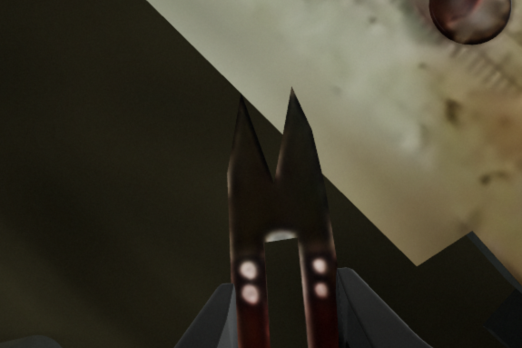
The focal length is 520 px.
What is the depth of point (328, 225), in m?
0.111
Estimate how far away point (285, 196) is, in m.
0.111
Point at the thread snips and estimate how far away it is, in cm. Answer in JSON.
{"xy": [291, 199], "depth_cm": 11.1}
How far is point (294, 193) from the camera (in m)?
0.111
